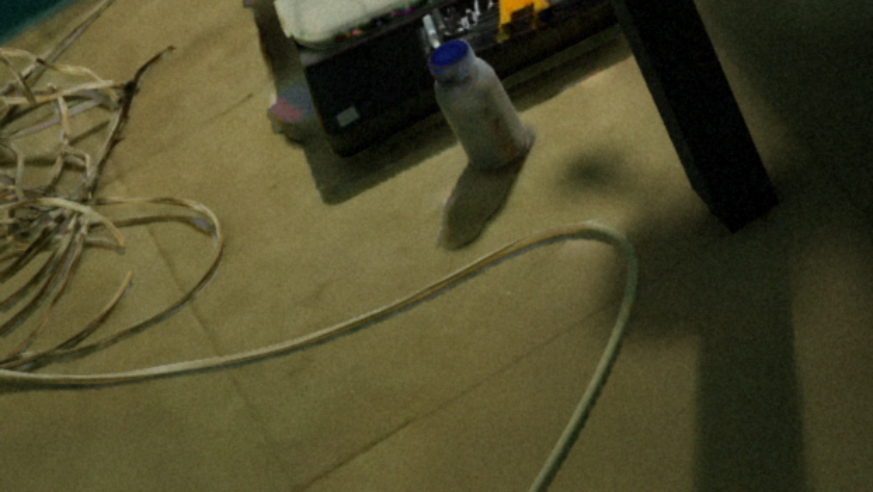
What's the distance to the small white bottle located at (x=473, y=113) from the camera position? Measure in m.

2.90 m.

Find the true width of the small white bottle located at (x=473, y=113). Measure in m.

0.05 m.

